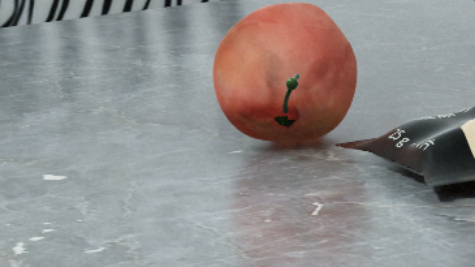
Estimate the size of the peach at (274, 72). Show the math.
Real size ≈ 4.3 cm
Opposite edges: (212, 72), (357, 72)
Size in pixels = 357 − 212 = 145 px
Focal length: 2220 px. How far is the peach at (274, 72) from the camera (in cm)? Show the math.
Distance from the camera = focal length × real size ÷ size in pixels = 2220 × 4.3 ÷ 145 = 65.8 cm
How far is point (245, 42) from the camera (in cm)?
64.7
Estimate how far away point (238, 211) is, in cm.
56.5
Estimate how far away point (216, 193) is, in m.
0.59
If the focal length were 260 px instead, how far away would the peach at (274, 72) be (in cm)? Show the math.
Distance from the camera = focal length × real size ÷ size in pixels = 260 × 4.3 ÷ 145 = 7.7 cm
